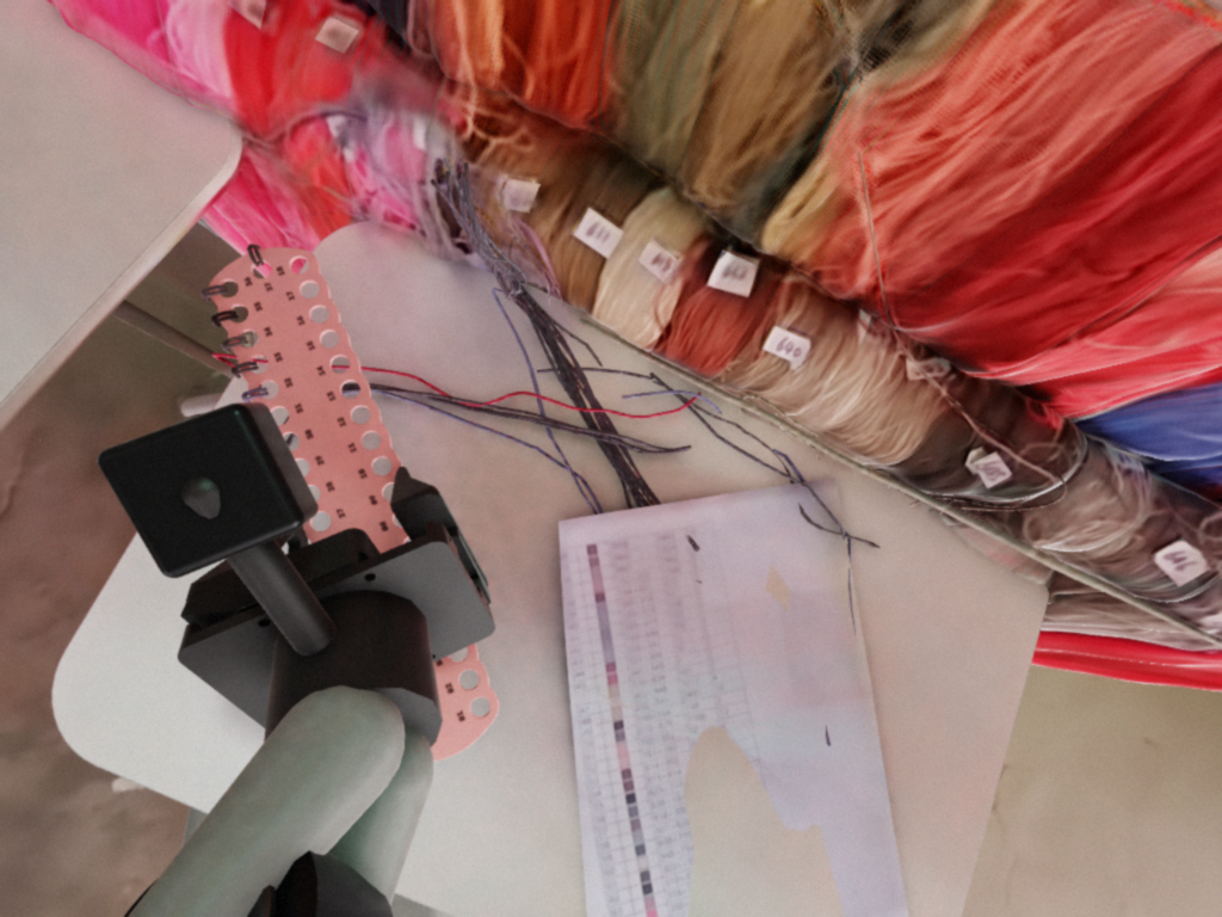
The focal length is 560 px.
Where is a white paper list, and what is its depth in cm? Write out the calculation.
Location: (777, 675)
Endpoints: (571, 721), (873, 698)
Size in the image = √((873 - 571)² + (721 - 698)²) = 303 px
Real size ≈ 20.6 cm
Depth = focal length × real size / size in the image = 560 × 20.6 / 303 = 38.1 cm
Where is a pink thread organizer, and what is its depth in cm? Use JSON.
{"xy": [273, 313], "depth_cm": 31.4}
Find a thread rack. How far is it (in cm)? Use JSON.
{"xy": [1035, 552], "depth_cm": 34.9}
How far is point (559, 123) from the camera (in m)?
0.33
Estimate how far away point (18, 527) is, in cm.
115.2
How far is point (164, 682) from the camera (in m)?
0.34
